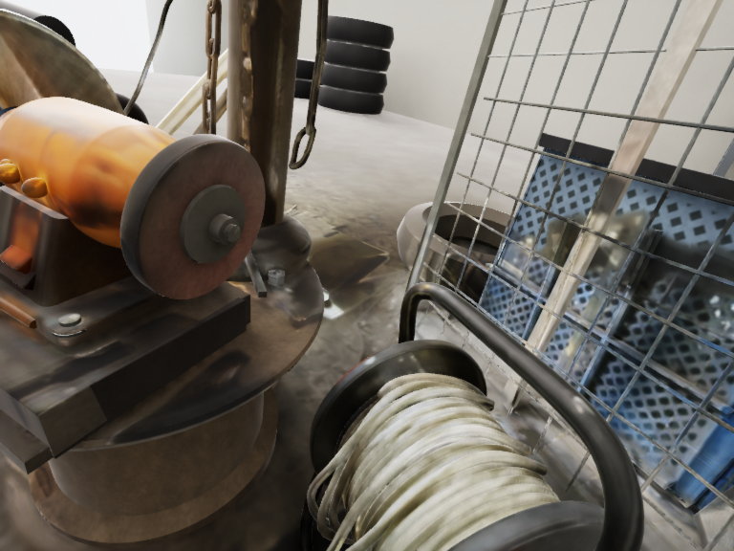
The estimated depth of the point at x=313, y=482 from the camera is forty centimetres.
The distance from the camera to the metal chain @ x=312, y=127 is forty-two centimetres.
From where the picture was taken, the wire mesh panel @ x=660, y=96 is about forty-two centimetres away.
